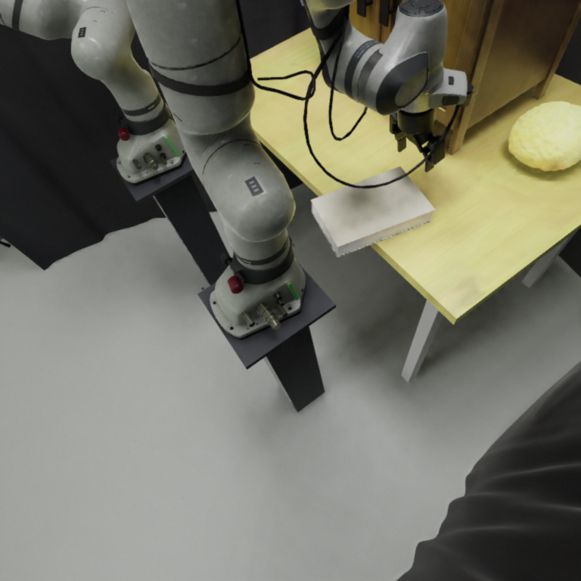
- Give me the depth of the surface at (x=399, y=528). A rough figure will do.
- 4ft
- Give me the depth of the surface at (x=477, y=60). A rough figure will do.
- 3ft
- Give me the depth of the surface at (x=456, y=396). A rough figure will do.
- 5ft
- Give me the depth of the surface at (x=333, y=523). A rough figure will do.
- 4ft
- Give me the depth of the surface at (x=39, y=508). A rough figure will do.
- 5ft
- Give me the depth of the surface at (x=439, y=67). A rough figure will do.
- 2ft
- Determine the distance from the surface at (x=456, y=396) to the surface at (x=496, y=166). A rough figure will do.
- 3ft
